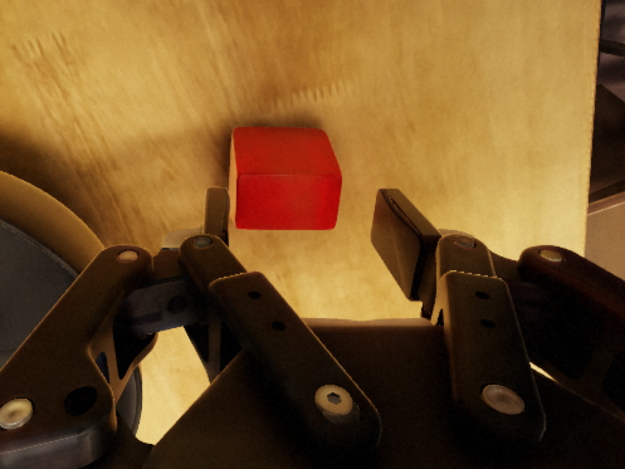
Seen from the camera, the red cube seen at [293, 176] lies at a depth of 6.8 inches.
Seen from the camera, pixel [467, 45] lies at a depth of 7.7 inches.
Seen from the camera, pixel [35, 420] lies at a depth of 2.5 inches.
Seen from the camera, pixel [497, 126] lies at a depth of 8.5 inches.
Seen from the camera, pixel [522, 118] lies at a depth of 8.5 inches.
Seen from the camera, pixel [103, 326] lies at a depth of 3.4 inches.
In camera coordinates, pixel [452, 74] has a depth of 7.9 inches.
